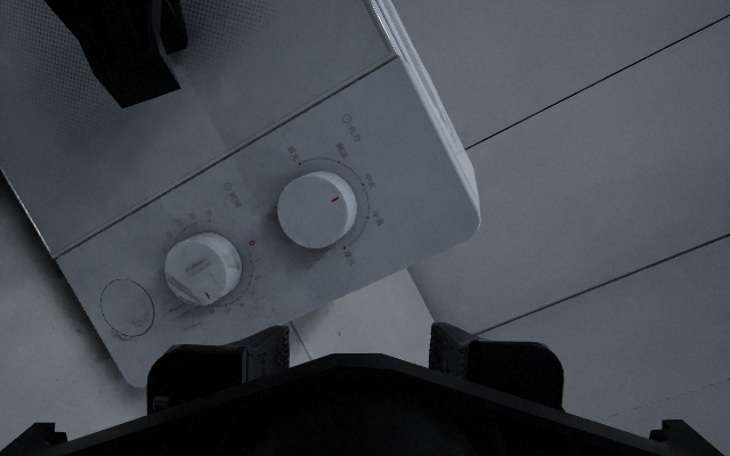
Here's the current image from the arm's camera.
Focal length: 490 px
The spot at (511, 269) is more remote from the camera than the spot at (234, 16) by 85 cm.
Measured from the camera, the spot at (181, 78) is 26 cm away.
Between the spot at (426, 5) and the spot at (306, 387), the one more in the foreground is the spot at (306, 387).
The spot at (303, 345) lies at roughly 56 cm from the camera.
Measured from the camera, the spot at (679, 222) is 101 cm away.
